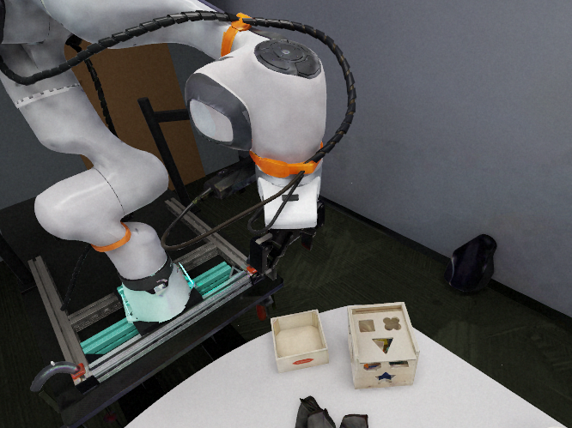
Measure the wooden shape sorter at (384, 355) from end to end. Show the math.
Physical size ≈ 19.4 cm
Endpoints: (380, 303), (387, 386)
Size in pixels = sqrt((387 - 380)^2 + (386 - 303)^2) = 83 px
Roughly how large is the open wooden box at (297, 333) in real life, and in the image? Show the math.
Physical size ≈ 14.4 cm
Endpoints: (294, 314), (304, 367)
Size in pixels = sqrt((304 - 294)^2 + (367 - 314)^2) = 54 px
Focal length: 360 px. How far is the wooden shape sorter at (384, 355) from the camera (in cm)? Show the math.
Depth = focal length * physical size / size in pixels = 360 * 19.4 / 83 = 84.1 cm
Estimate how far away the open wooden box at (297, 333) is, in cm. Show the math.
Depth = focal length * physical size / size in pixels = 360 * 14.4 / 54 = 96.0 cm
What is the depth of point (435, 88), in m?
1.711
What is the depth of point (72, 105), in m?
0.622
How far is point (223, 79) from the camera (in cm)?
39.3
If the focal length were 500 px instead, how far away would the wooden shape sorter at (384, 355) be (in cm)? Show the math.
Depth = focal length * physical size / size in pixels = 500 * 19.4 / 83 = 116.9 cm
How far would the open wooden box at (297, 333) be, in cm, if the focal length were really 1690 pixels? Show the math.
Depth = focal length * physical size / size in pixels = 1690 * 14.4 / 54 = 450.7 cm
